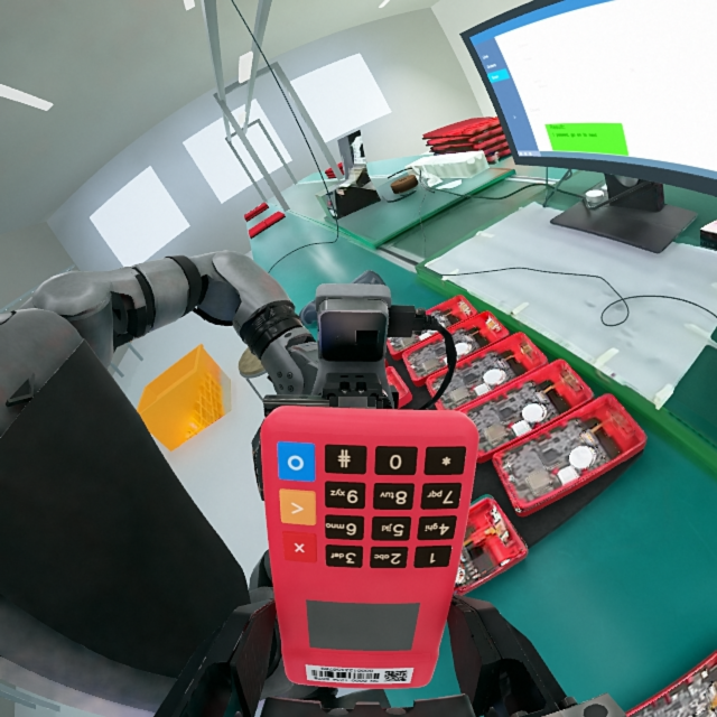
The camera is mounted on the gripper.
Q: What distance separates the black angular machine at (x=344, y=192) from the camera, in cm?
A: around 114.7 centimetres
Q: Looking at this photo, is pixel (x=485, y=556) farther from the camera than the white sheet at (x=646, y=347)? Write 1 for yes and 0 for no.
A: 0
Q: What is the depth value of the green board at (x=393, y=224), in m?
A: around 0.878 metres
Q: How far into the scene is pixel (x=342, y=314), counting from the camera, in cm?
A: around 20.5 centimetres
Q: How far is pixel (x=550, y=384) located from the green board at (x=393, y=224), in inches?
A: around 26.9 inches
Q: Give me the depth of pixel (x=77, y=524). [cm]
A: around 10.2 centimetres
